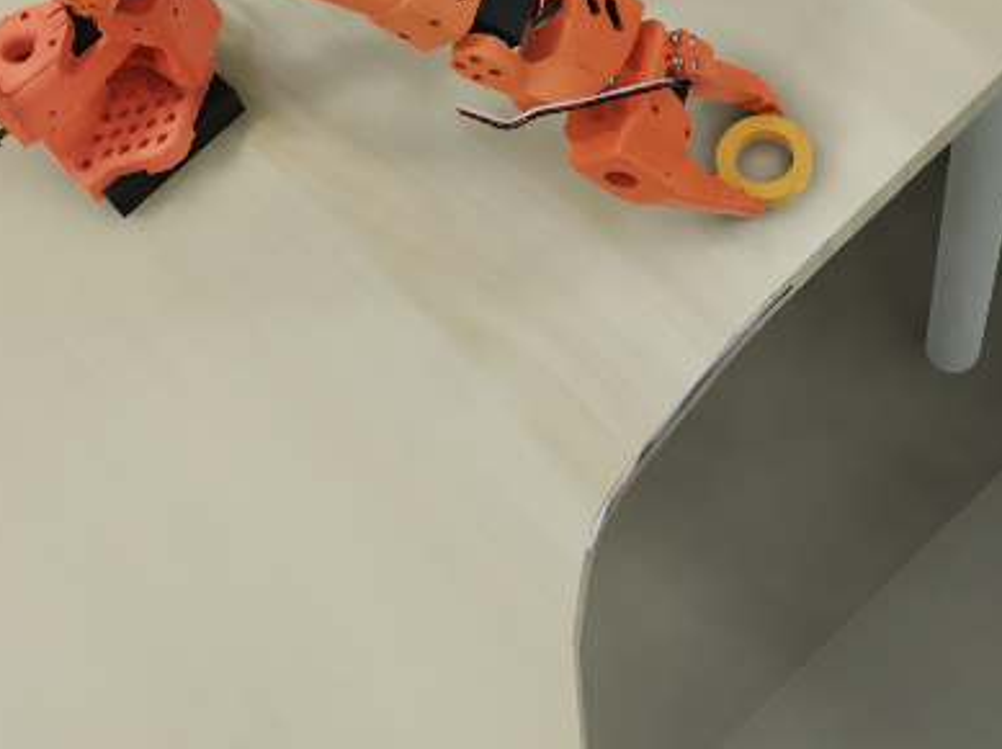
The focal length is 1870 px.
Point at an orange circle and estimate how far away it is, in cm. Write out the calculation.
Location: (725, 166)
Endpoints: (729, 131), (806, 184)
Size in the image = sqrt((806 - 729)^2 + (184 - 131)^2) = 93 px
Actual size: about 4.3 cm
Distance from the camera = focal length * actual size / size in the image = 1870 * 4.3 / 93 = 86.5 cm
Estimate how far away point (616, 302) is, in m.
0.830
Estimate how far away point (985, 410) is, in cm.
154.4
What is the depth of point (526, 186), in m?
0.861
